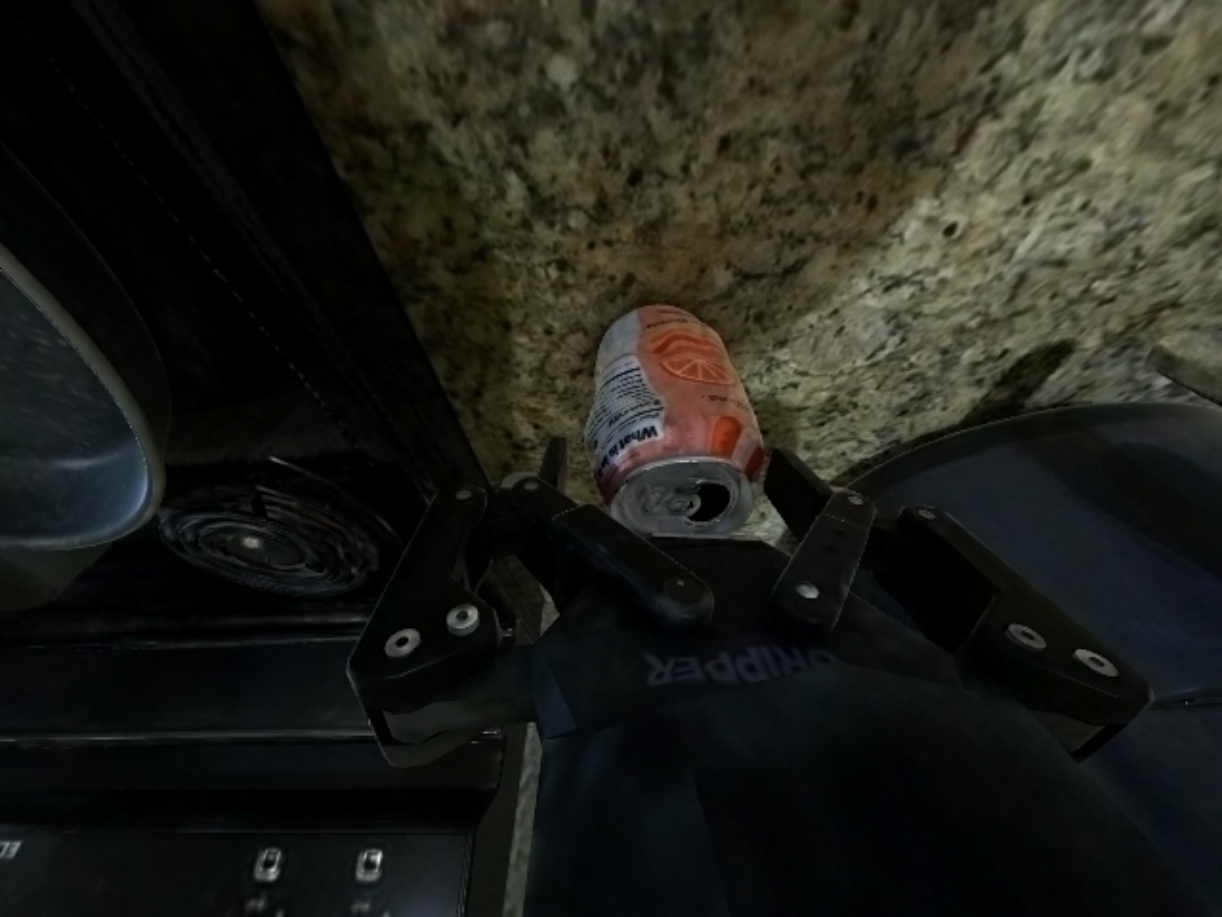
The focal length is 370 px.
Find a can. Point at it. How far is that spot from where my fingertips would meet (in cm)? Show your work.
Where the fingertips would meet: at (666, 448), depth ~ 17.0 cm
Can: at (638, 434), depth ~ 12.9 cm
Forward = object depth - fingertip depth = 12.9 - 17.0 = -4.1 cm
Right of the fingertips ~ -1.5 cm
Down from the fingertips ~ -0.4 cm
Straight-line distance = sqrt(forward**2 + right**2 + down**2) = sqrt((-4.1)**2 + (-1.5)**2 + (-0.4)**2) = 4.4 cm
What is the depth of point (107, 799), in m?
0.308
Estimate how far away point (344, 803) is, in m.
0.288
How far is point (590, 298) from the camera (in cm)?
20.3
